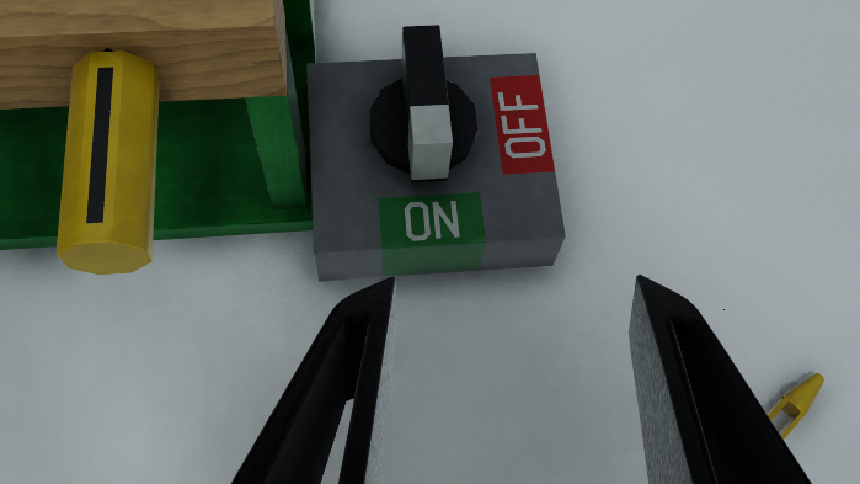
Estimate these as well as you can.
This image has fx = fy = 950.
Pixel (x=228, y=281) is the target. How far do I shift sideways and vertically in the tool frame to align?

left by 3.0 inches, then down by 3.3 inches

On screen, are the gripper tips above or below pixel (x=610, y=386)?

above

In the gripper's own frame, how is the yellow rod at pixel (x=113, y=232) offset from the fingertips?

left by 2.8 inches, then down by 0.8 inches, then forward by 1.7 inches

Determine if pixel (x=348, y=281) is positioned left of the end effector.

yep

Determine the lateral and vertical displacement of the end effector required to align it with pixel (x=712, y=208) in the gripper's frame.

right by 2.6 inches, then down by 3.1 inches

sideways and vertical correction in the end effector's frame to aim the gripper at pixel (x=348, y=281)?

left by 1.6 inches, then down by 3.4 inches

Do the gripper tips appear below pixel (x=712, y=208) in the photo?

yep

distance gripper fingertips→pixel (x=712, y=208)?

approximately 7.1 inches

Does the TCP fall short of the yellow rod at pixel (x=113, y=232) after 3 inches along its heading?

nope

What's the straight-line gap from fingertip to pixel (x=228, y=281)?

approximately 6.3 inches

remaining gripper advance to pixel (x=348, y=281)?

approximately 4.6 inches

